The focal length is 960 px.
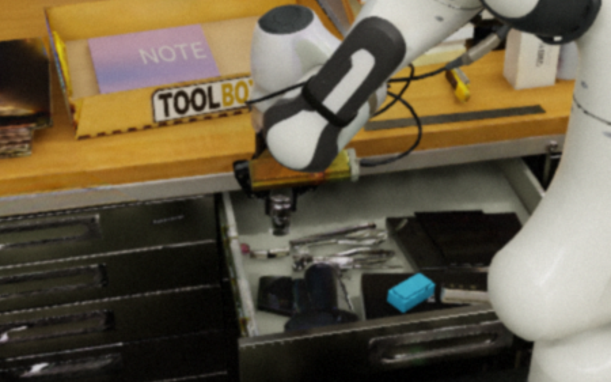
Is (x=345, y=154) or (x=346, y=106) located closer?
(x=346, y=106)

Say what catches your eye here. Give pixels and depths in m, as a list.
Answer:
- light blue block [413, 297]: 1.360 m

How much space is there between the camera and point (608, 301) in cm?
93.3

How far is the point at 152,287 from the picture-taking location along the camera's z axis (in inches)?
63.13

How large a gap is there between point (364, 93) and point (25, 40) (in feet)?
2.931

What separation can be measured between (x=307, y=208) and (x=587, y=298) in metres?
0.762

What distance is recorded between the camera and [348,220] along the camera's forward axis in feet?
5.259

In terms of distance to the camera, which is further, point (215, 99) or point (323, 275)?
point (215, 99)

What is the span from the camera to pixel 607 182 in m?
0.879

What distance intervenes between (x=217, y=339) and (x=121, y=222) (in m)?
0.310

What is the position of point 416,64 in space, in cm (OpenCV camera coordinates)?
(19.7, -22.5, 170.6)

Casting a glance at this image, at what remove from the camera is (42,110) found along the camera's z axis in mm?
1491

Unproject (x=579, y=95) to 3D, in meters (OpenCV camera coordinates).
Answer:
(0.249, -0.087, 0.875)

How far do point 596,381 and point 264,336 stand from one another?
0.438 metres

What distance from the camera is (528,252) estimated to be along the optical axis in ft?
3.054

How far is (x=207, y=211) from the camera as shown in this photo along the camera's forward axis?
5.041 feet

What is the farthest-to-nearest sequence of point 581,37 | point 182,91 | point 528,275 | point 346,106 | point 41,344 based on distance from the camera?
point 41,344 > point 182,91 > point 346,106 > point 528,275 > point 581,37

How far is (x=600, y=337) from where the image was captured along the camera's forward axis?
103.0cm
